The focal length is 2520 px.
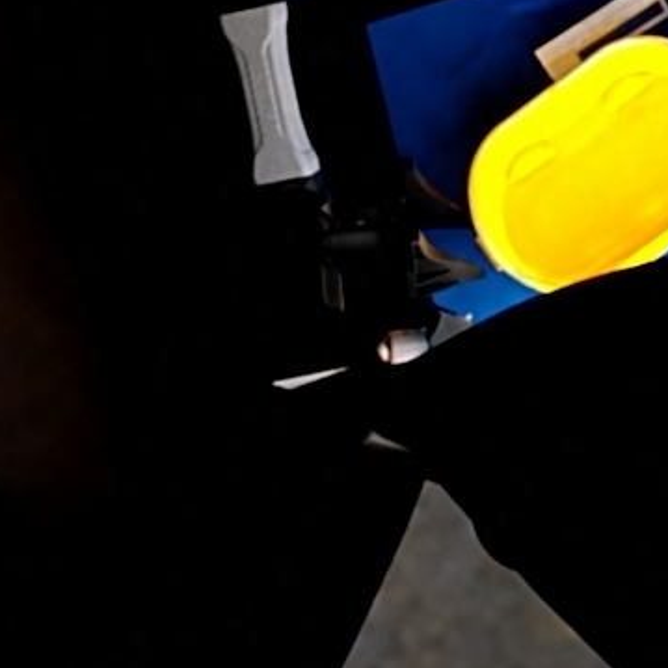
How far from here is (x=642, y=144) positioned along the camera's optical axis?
2.796 metres

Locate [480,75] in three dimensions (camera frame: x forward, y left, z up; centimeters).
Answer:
(285.4, -16.4, 29.0)

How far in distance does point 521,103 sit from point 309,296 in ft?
1.208

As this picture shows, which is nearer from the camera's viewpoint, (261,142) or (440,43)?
(261,142)

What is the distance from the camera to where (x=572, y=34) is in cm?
273.1

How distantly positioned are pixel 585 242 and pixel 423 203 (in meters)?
0.190

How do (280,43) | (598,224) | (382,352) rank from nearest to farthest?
(382,352) → (280,43) → (598,224)

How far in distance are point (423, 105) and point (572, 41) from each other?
0.213 metres

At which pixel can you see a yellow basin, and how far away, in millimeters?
[577,211], 2804 millimeters

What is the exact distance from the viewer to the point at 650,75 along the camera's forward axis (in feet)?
9.073

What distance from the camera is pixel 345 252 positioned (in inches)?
106.50

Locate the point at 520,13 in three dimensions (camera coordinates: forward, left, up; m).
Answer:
(2.853, -0.208, 0.358)

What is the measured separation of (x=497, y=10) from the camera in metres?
2.860

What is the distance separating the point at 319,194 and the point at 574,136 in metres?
0.332

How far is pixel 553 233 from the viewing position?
280.7cm

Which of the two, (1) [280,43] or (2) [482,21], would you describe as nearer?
(1) [280,43]

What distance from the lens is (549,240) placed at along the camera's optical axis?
9.209ft

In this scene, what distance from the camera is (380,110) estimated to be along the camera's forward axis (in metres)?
2.880
